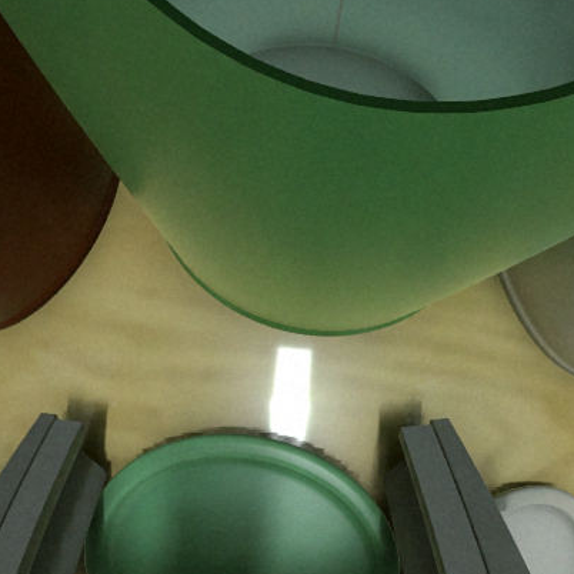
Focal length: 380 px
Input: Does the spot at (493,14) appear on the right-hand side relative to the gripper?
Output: Yes.
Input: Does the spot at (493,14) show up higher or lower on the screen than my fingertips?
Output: Higher.
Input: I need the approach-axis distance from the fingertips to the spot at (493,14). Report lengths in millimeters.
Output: Approx. 29 millimeters.
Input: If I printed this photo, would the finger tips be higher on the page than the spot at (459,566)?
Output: Yes.
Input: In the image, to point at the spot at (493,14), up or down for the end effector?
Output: Up.
